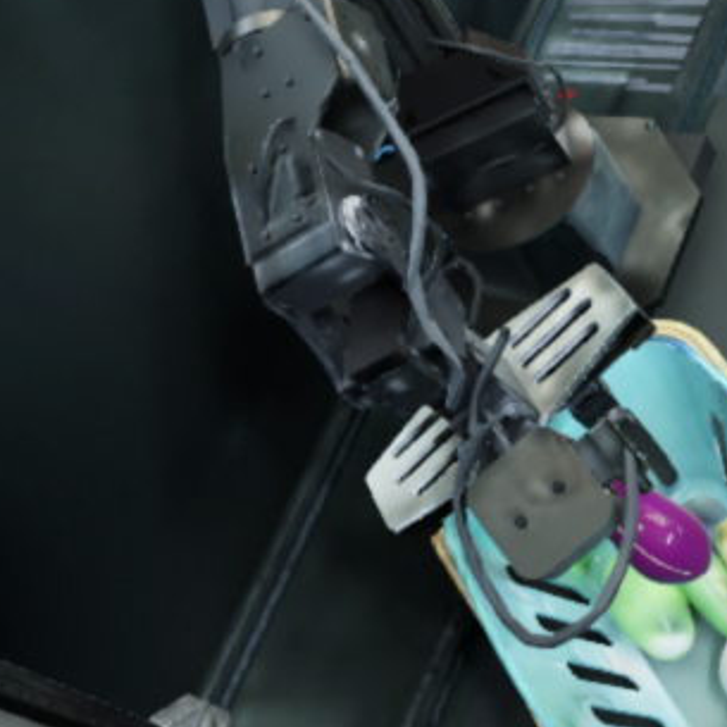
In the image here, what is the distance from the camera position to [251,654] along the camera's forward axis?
931 mm

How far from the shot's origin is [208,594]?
3.112 feet

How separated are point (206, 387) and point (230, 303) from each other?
0.066m

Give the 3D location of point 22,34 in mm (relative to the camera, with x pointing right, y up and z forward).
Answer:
(-218, 212, 844)

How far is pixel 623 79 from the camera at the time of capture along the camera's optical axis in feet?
3.319

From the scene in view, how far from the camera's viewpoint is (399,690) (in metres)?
0.858

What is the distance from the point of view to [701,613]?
0.745 metres

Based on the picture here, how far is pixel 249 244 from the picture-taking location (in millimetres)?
516

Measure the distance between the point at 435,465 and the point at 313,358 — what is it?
1.551 ft

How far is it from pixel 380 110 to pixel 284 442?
570 millimetres

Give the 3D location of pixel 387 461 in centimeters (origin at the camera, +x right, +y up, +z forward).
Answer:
(1.2, -4.6, 60.7)

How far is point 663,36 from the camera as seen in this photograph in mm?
1010

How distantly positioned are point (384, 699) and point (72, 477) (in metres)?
0.251

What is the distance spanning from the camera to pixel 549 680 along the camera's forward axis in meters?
0.683

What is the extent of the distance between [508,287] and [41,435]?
1.055 ft

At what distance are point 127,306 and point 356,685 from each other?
0.296m

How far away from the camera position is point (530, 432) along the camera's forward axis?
50.0 centimetres

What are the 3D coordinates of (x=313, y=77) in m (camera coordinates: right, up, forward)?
(-0.019, 0.113, 0.509)
